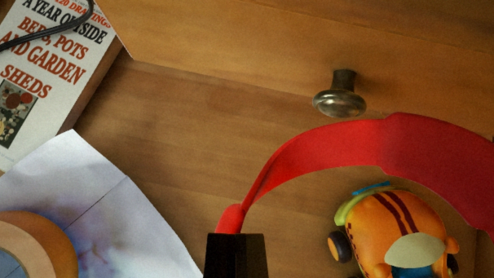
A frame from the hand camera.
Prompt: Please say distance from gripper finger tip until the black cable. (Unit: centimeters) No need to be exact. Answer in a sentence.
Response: Right now, the black cable is 32 centimeters from the gripper tips.

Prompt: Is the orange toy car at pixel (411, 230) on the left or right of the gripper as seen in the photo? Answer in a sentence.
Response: Aligning the TCP with the orange toy car requires a shift to the right.

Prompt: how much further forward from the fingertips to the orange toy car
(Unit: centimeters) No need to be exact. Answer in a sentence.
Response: The approach depth from the fingertips to the orange toy car is about 13 centimeters.

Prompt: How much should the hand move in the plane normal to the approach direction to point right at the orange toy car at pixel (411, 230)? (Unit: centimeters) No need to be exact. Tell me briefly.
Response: You'd move 14 centimeters right and 11 centimeters down.

